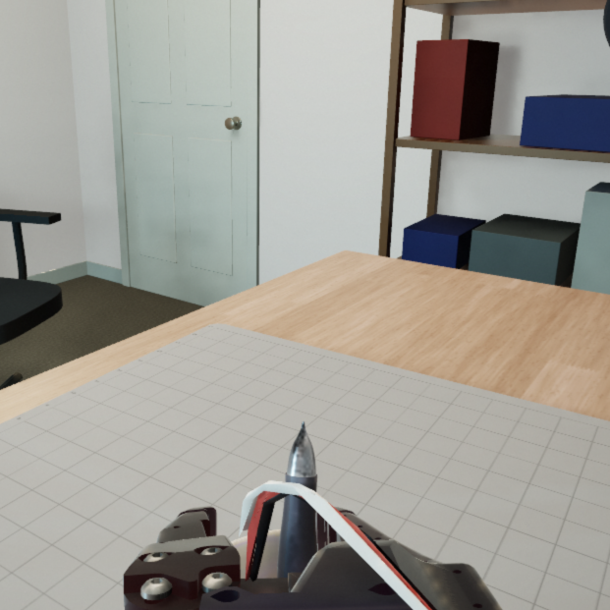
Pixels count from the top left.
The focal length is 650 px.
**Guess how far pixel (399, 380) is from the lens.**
22.0 inches

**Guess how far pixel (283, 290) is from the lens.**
31.4 inches

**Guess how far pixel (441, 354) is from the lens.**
24.5 inches

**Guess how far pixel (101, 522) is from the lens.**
14.7 inches

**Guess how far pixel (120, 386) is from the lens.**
21.1 inches

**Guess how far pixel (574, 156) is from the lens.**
71.4 inches

